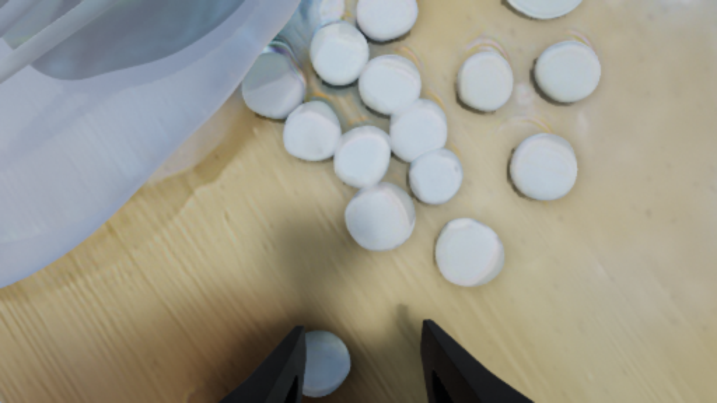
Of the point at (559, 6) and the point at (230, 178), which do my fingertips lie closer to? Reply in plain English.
The nearer one: the point at (230, 178).
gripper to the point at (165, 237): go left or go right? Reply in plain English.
That's left.
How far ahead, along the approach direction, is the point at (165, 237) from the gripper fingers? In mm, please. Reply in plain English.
Around 40 mm forward.
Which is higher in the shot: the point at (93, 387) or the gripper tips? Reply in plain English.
The gripper tips are higher in the shot.
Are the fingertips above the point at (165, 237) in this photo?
No.
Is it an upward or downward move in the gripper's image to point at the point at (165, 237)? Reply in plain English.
That's a move up.
